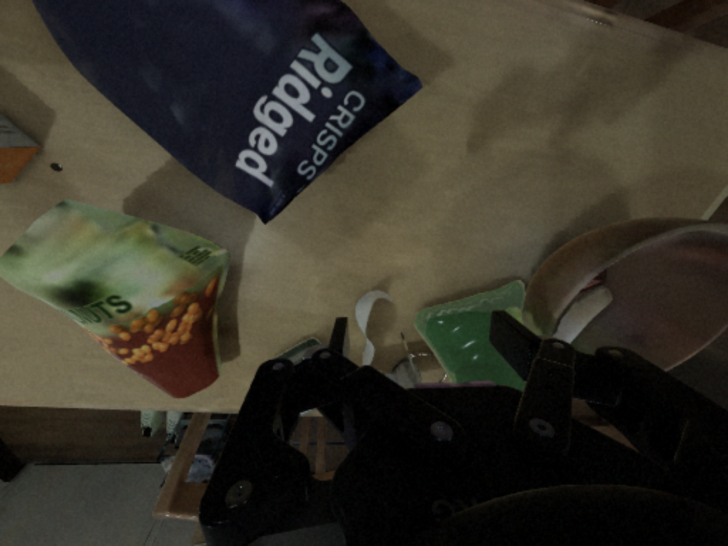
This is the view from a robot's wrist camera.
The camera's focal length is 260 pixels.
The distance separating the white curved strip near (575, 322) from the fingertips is 44.9 centimeters.
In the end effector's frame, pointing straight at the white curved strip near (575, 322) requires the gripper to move down.
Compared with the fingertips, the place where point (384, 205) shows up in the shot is higher.
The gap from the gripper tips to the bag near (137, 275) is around 29.9 centimeters.
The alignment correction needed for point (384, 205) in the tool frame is 0.5 centimeters left and 6.8 centimeters up.
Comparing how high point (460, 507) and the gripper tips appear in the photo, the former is lower.
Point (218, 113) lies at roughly 24.2 centimeters from the camera.
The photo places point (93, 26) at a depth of 21.4 centimeters.
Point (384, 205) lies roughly 23.9 centimeters from the fingertips.
